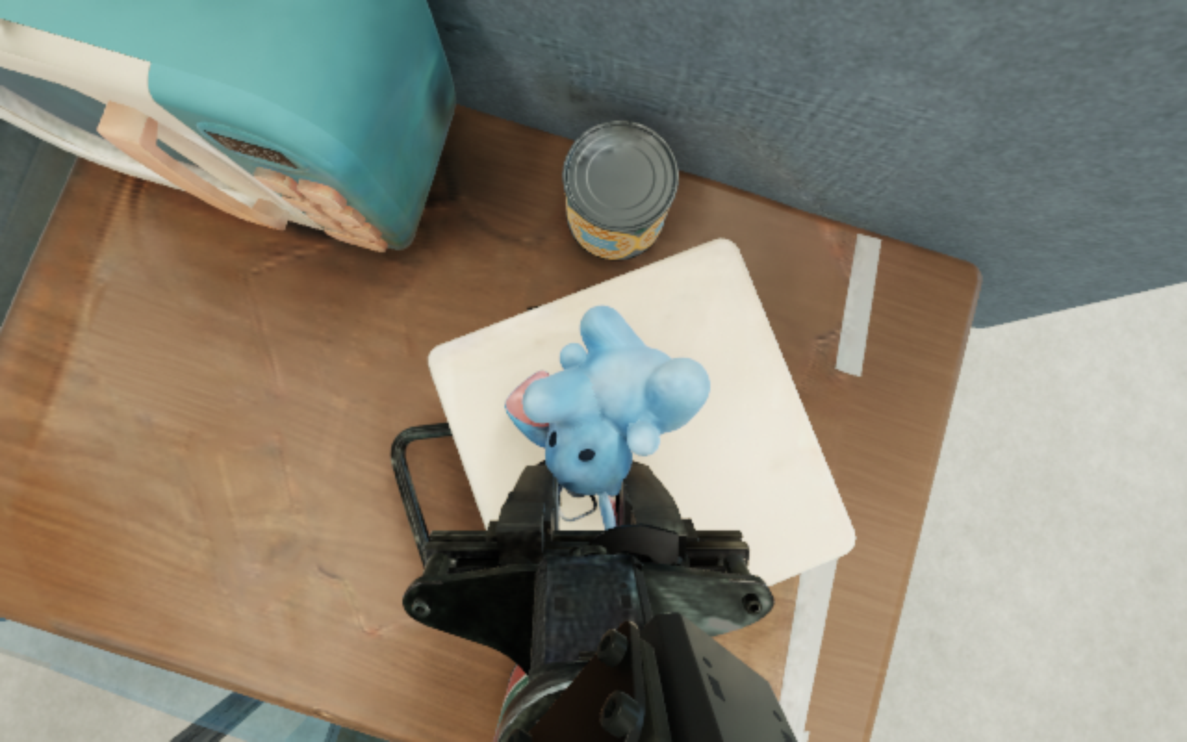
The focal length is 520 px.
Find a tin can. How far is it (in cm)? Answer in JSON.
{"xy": [609, 186], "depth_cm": 28.7}
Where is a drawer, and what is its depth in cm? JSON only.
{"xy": [442, 429], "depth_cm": 28.1}
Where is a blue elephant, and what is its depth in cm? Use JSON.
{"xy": [653, 388], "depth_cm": 16.6}
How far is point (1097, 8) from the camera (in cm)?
16.9
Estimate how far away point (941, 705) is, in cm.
94.3
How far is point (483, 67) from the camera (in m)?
0.30
